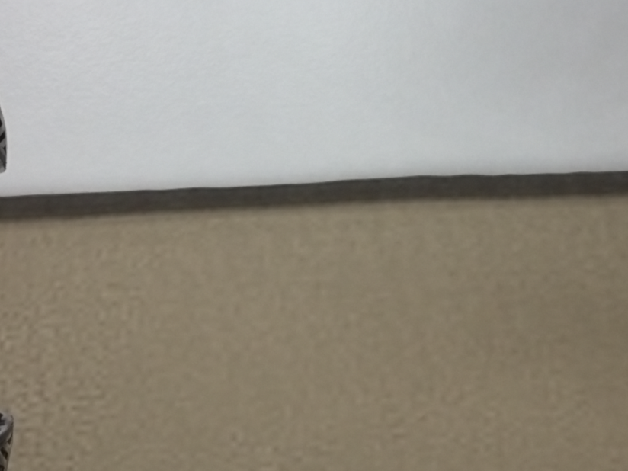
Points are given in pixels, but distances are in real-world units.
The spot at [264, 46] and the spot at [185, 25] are 0.027 meters apart.
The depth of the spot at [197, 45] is 0.356 meters.
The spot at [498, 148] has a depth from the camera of 0.327 meters.
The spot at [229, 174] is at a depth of 0.339 meters.
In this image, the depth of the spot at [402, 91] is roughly 0.338 meters.
